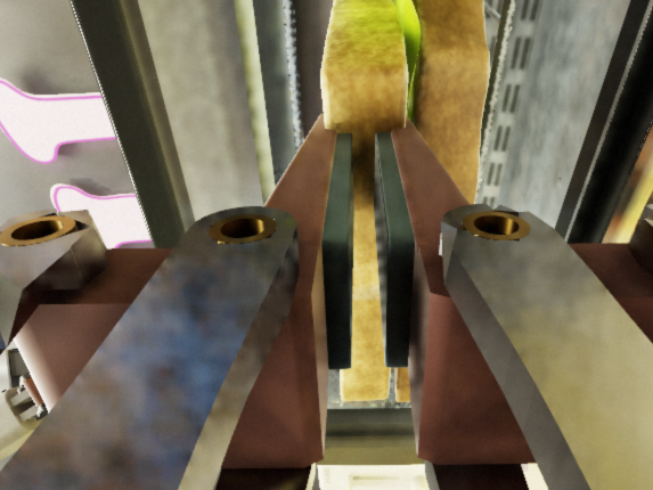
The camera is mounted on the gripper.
Please report how much more distance separates the camera from point (213, 55) than from point (291, 168).
172 millimetres.

Please report how much more distance separates the camera from point (223, 111) than from point (446, 351).
220 millimetres.

Please report how much more distance separates the camera from point (24, 417) than from point (348, 23).
301 millimetres.

From the camera, how far is point (425, 246)?
48 millimetres.

